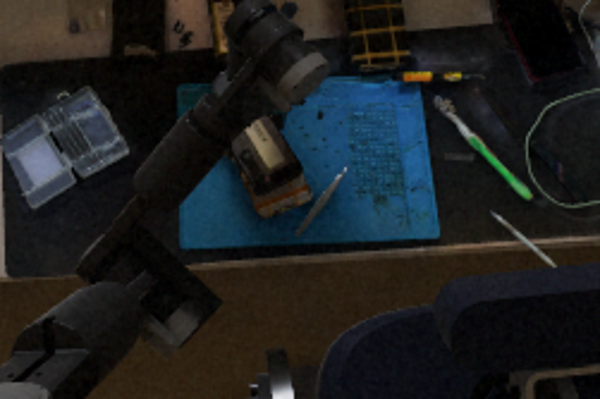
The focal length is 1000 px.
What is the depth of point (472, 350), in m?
0.54
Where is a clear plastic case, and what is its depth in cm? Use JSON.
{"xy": [37, 146], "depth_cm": 136.4}
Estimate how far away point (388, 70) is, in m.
1.39
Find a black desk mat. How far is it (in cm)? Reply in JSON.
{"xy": [460, 221], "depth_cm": 130.9}
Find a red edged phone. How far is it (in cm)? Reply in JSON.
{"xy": [536, 22], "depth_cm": 138.6}
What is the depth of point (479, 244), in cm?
129.9
